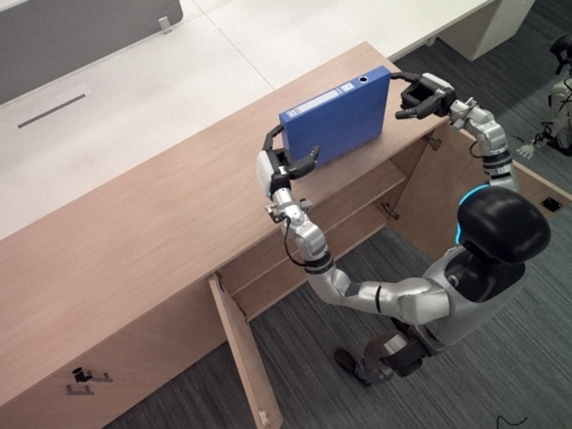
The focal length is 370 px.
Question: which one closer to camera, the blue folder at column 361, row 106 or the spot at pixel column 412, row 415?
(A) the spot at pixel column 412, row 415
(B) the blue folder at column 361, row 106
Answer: B

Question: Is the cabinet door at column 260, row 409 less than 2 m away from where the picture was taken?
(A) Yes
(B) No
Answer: A

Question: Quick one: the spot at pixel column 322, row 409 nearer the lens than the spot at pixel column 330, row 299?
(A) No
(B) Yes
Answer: A

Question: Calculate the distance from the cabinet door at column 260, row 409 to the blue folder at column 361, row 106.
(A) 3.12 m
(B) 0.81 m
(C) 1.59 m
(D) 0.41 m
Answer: B

